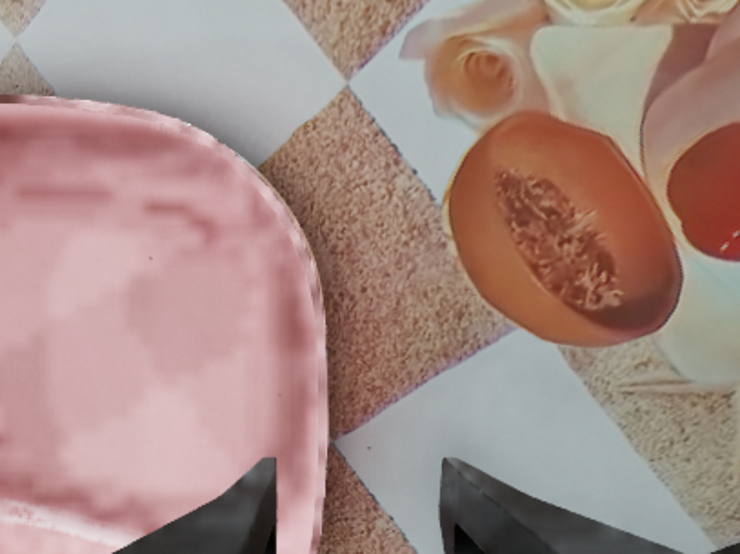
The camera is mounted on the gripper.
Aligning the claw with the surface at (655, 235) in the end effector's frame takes 6.0 centimeters to the right and 4.9 centimeters up.
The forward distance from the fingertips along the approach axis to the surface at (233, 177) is 4.8 centimeters.
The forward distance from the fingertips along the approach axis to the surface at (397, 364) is 3.7 centimeters.
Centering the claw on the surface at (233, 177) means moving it 2.8 centimeters to the left and 5.4 centimeters up.
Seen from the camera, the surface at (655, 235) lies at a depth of 15.7 centimeters.
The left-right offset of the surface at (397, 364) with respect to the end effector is 1.2 centimeters to the right.
